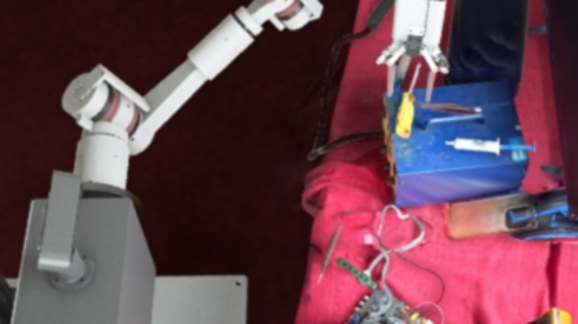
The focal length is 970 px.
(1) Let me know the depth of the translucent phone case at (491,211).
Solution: Roughly 1.86 m
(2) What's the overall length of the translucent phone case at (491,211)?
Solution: Roughly 0.17 m
